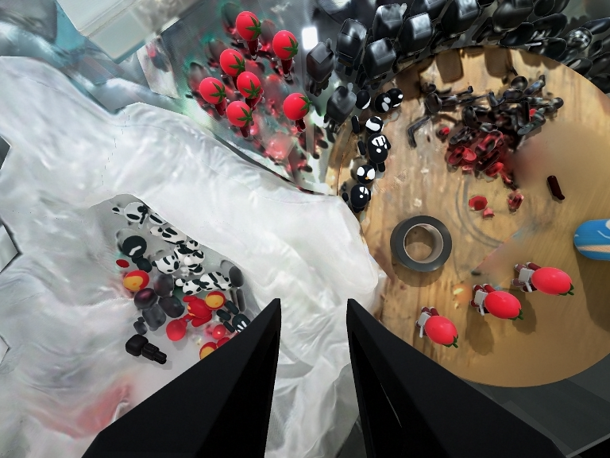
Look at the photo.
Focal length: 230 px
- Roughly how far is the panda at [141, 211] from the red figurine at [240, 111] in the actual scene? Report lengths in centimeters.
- Roughly 16.5 centimeters.
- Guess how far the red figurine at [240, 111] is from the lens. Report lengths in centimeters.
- Roughly 24.0 centimeters.
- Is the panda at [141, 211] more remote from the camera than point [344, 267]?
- Yes.
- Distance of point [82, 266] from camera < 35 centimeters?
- Yes.
